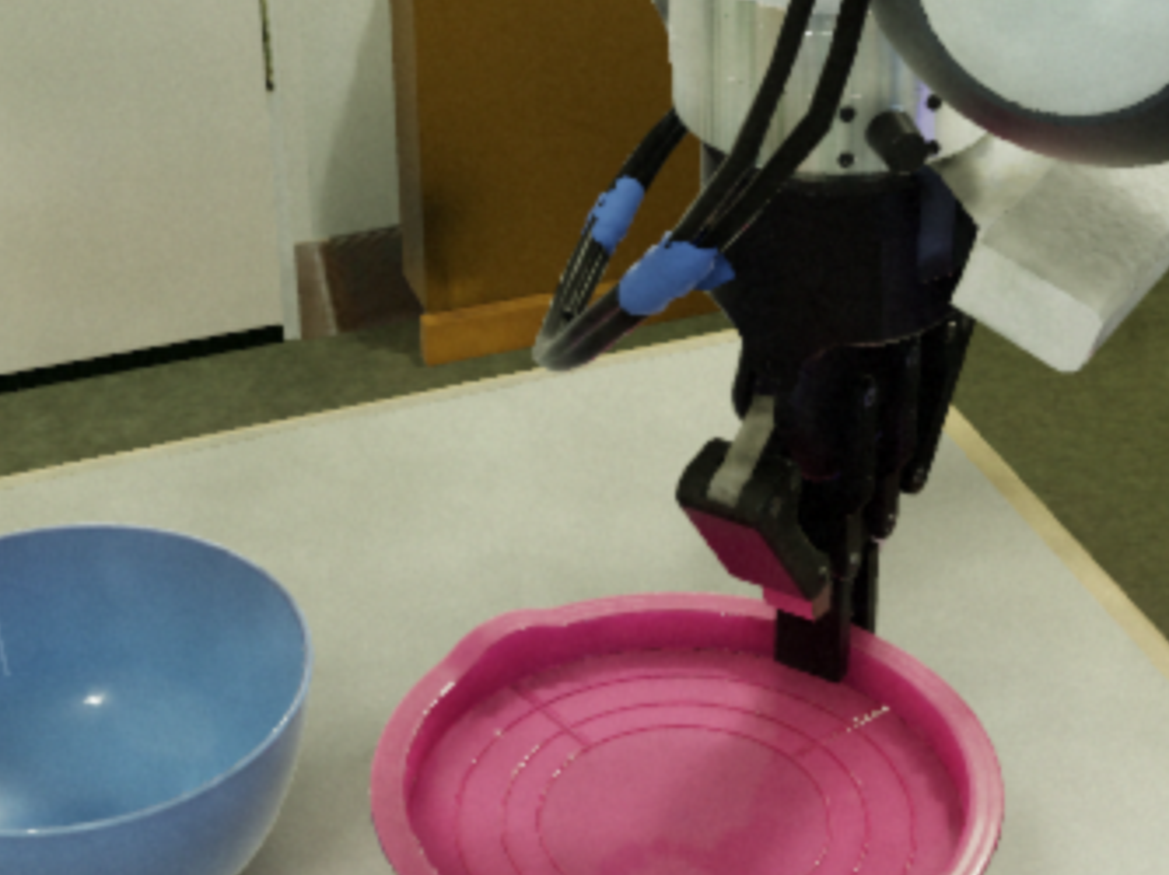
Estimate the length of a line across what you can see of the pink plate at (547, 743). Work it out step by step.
Physical span ≈ 17.3 cm
Edge pixels: (371, 806), (1003, 806)
Span in pixels = 1003 − 371 = 632 px
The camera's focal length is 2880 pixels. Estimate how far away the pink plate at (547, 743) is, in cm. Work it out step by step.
Depth = focal length × physical span ÷ span in pixels = 2880 × 17.3 ÷ 632 = 78.8 cm
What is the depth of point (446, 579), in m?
1.003
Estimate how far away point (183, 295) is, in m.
2.576
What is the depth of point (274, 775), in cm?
82.0
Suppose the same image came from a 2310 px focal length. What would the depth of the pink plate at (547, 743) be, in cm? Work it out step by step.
Depth = focal length × physical span ÷ span in pixels = 2310 × 17.3 ÷ 632 = 63.2 cm
